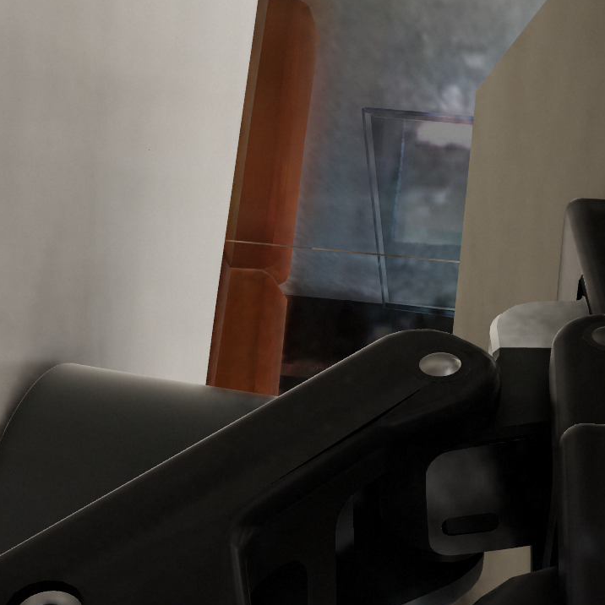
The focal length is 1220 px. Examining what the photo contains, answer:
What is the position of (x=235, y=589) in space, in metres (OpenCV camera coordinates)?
(-0.005, 0.022, 0.094)

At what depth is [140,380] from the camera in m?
0.331

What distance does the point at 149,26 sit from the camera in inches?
16.01

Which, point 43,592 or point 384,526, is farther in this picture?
point 384,526

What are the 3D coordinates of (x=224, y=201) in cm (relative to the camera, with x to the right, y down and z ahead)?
(-3.5, -4.6, 55.7)

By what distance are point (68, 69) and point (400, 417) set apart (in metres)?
0.236

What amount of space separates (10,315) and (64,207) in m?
0.044

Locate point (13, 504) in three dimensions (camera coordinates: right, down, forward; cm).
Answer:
(-6.6, 4.7, 28.8)

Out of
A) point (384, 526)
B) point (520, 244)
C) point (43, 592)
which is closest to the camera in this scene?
point (43, 592)

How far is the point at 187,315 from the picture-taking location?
505 millimetres

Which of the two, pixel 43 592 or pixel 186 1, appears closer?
pixel 43 592

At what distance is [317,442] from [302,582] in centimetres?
1.3

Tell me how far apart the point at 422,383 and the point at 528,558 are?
0.351 ft

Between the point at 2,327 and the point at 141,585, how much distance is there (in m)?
0.213

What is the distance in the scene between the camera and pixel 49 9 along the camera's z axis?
0.310 meters

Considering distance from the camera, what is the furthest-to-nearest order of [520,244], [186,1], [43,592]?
1. [186,1]
2. [520,244]
3. [43,592]

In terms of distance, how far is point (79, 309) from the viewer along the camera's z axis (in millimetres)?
357

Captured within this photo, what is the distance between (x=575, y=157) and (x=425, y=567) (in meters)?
0.096

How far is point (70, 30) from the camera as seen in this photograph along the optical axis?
0.327 metres

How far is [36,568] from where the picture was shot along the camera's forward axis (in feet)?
0.314

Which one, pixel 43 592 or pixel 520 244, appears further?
pixel 520 244

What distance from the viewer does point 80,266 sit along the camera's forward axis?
35.5cm

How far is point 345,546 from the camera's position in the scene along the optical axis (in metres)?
0.129
